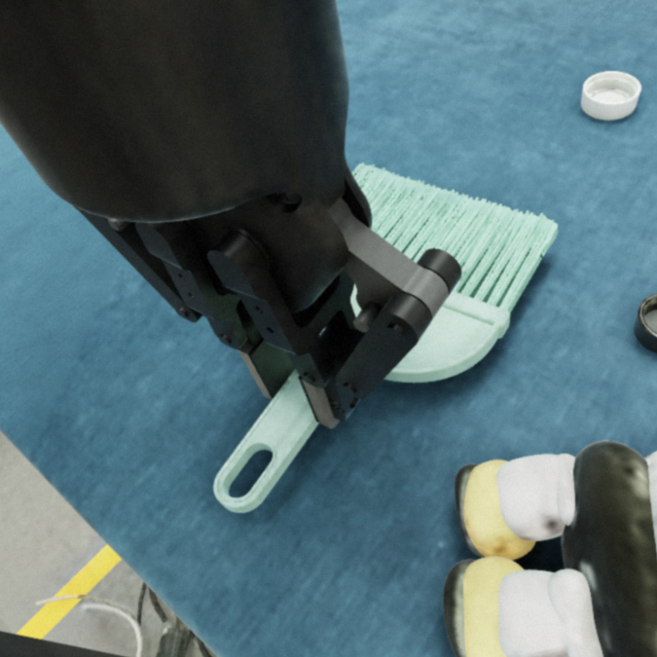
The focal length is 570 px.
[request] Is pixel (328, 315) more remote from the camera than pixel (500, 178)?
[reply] No.
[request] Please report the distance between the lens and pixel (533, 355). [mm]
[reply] 248
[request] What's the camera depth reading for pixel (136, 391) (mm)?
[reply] 283
